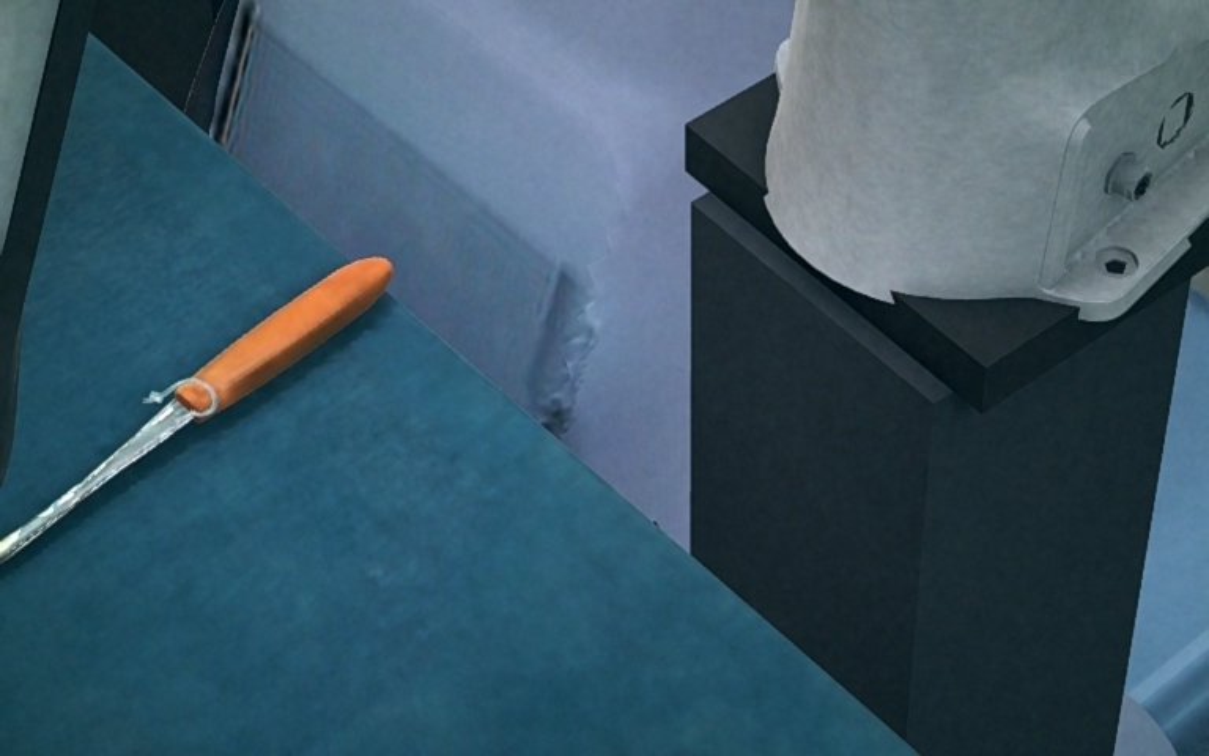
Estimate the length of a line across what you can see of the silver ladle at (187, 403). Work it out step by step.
Real size ≈ 1.7 cm
Edge pixels: (174, 384), (201, 423)
Apparent size = √((201 - 174)² + (423 - 384)²) = 47 px
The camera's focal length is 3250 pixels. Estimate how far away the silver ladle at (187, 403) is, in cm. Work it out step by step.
Distance = focal length · real size / apparent size = 3250 · 1.7 / 47 = 117.6 cm
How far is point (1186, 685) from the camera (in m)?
1.662
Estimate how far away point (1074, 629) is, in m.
1.402
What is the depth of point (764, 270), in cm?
125.7
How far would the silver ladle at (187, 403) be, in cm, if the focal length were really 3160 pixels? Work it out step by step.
Distance = focal length · real size / apparent size = 3160 · 1.7 / 47 = 114.3 cm
